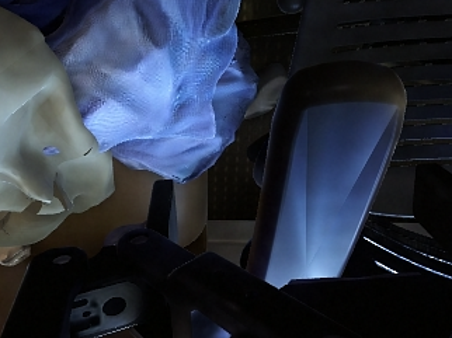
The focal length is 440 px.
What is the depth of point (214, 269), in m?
0.091
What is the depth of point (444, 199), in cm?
13.9
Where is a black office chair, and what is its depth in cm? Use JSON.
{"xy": [357, 108], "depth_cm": 16.1}
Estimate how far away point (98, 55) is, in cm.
40.0
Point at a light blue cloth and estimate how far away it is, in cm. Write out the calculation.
Location: (115, 30)
Edges: (75, 104), (237, 28)
Apparent span = sqrt((237 - 75)**2 + (104 - 28)**2) = 179 px
True span ~ 16.3 cm
Depth = focal length * true span / apparent span = 440 * 16.3 / 179 = 40.1 cm
